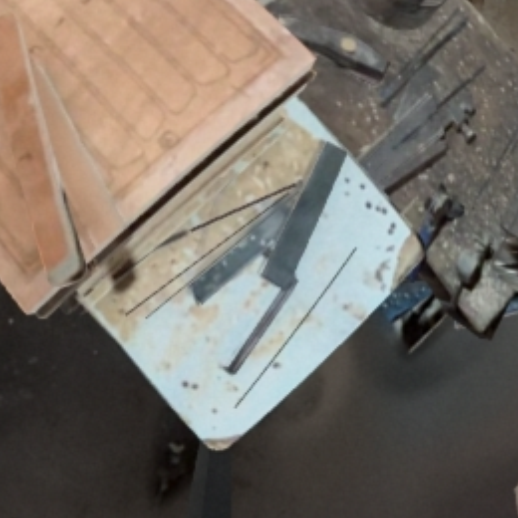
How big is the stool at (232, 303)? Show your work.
Actual size ≈ 26.7 cm
Edge pixels: (151, 385), (365, 171)
Apparent size = √((365 - 151)² + (385 - 171)²) = 303 px
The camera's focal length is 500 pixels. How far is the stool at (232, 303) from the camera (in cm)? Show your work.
Depth = focal length × actual size / apparent size = 500 × 26.7 / 303 = 44.1 cm
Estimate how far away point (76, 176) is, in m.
0.288
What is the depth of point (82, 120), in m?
0.290
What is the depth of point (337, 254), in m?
0.421
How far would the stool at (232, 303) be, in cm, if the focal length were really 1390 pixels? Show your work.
Depth = focal length × actual size / apparent size = 1390 × 26.7 / 303 = 122.5 cm
